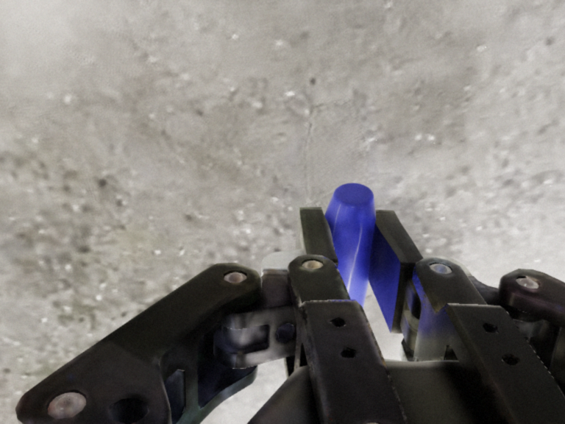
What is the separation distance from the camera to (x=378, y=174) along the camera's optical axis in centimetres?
24.2

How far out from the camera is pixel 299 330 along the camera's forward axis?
10.6 centimetres

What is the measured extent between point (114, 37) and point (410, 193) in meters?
0.14

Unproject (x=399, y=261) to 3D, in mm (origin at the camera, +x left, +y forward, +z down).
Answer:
(-30, 138, 13)

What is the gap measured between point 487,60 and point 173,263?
0.558 ft

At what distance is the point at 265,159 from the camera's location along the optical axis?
24.0cm

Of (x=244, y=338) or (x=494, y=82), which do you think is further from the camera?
(x=494, y=82)

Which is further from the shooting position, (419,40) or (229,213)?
(229,213)

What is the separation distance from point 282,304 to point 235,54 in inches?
5.07

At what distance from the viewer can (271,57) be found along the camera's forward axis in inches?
8.53

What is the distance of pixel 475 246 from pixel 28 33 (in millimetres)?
219

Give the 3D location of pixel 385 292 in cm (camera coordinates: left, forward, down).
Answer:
(-2.9, 15.1, 2.2)

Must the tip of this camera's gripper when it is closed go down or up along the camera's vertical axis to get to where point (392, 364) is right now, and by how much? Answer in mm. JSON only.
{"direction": "down", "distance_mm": 20}

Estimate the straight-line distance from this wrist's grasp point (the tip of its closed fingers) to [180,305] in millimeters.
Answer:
77

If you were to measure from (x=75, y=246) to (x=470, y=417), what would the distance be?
0.23m

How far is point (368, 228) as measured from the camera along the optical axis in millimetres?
157

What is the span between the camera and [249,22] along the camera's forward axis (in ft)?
0.69

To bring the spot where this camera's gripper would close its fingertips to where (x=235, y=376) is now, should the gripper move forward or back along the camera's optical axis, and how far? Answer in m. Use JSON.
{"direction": "back", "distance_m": 0.050}

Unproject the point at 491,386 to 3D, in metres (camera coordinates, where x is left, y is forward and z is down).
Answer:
(-0.033, 0.086, 0.027)

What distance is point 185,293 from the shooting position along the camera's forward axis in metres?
0.11

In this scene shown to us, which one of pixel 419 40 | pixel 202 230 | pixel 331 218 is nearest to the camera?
pixel 331 218

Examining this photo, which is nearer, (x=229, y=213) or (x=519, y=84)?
(x=519, y=84)

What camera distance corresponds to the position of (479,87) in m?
0.22

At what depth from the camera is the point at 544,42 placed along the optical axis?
211mm

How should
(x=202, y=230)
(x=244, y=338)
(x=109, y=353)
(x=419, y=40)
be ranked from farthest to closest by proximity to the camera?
(x=202, y=230)
(x=419, y=40)
(x=244, y=338)
(x=109, y=353)

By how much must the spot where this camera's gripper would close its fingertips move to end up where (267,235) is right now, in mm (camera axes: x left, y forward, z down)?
(27, 86, 3)
